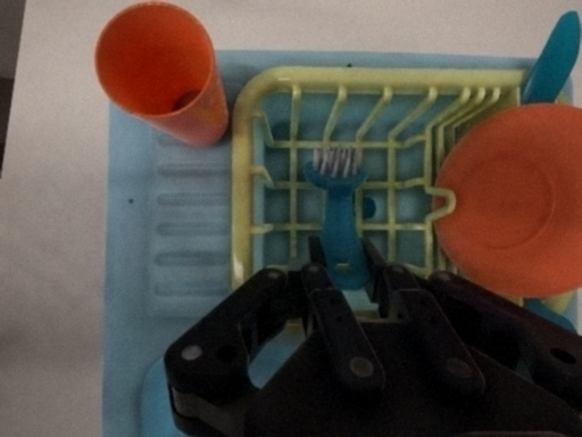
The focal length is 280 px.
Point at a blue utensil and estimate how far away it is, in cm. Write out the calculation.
Position in the image: (549, 71)
Opposite edges: (541, 54), (571, 70)
Span in the image = sqrt((571 - 541)^2 + (70 - 54)^2) = 34 px
Real span ≈ 1.7 cm
Depth = focal length * real span / span in the image = 280 * 1.7 / 34 = 14.0 cm
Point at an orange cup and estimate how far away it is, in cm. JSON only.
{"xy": [175, 60], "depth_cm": 12.3}
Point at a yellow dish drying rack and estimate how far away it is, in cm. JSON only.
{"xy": [500, 81], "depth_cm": 14.9}
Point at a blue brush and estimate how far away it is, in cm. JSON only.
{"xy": [341, 244], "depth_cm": 16.2}
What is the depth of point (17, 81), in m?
0.249
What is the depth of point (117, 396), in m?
0.147
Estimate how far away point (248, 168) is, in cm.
14.4
